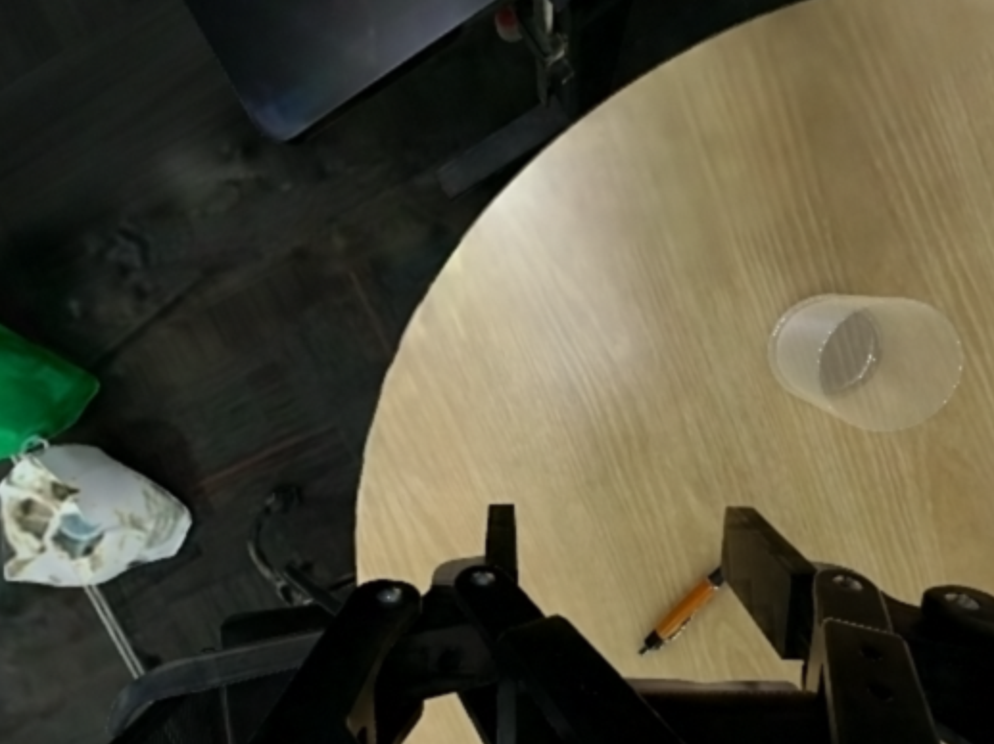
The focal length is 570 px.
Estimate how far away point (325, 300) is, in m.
1.228
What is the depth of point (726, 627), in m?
0.475
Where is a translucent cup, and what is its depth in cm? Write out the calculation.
Location: (904, 365)
Edge pixels: (861, 427), (868, 297)
Apparent span = sqrt((868 - 861)**2 + (427 - 297)**2) = 130 px
Actual span ~ 8.3 cm
Distance from the camera = focal length * actual span / apparent span = 570 * 8.3 / 130 = 36.4 cm
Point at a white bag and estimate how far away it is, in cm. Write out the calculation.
Location: (96, 532)
Edge pixels: (82, 586), (99, 448)
Apparent span = sqrt((99 - 82)**2 + (586 - 448)**2) = 139 px
Actual span ~ 31.0 cm
Distance from the camera = focal length * actual span / apparent span = 570 * 31.0 / 139 = 127.1 cm
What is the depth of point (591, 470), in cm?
46.7
